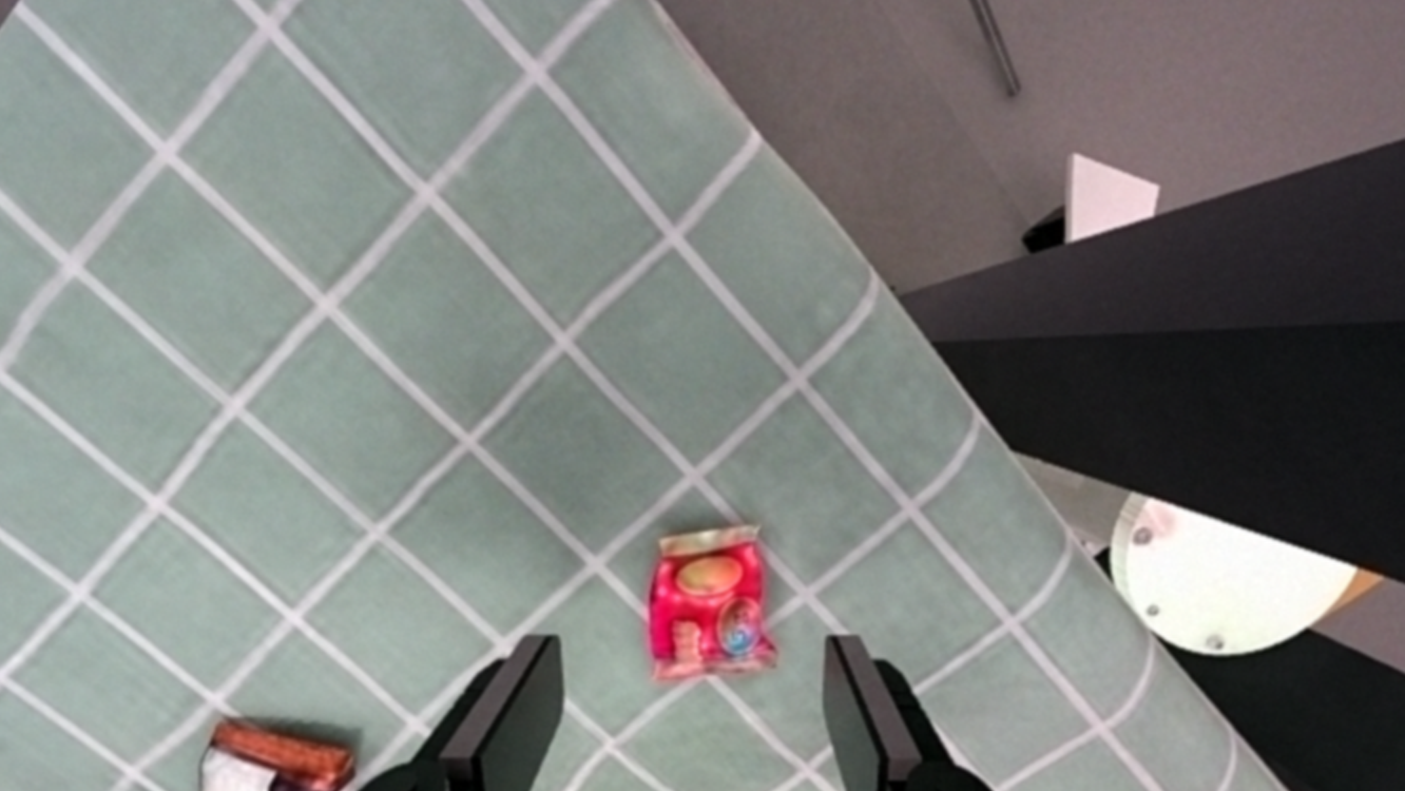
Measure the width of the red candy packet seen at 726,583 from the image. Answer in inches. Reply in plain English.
I'd put it at 1.2 in.
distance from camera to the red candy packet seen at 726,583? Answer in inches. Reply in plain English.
The camera is 5.3 in from the red candy packet seen at 726,583.
